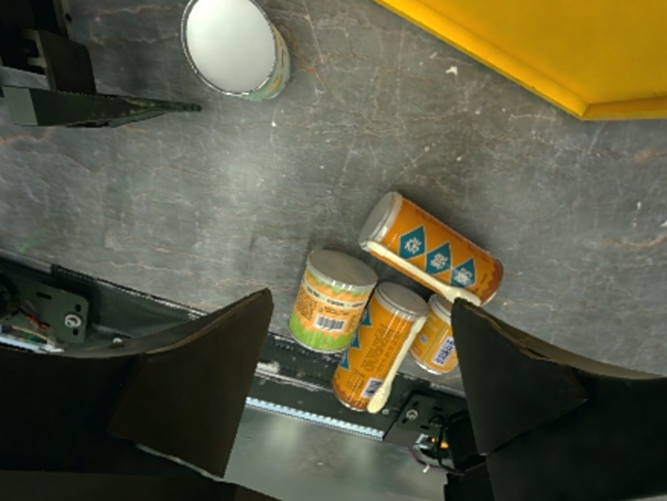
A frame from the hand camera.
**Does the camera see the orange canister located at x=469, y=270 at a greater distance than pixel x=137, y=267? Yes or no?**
no

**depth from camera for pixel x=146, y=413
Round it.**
about 7 centimeters

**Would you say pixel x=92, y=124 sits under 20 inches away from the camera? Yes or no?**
yes

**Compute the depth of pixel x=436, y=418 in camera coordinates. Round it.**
about 40 centimeters

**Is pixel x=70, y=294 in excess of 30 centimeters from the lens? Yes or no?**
yes

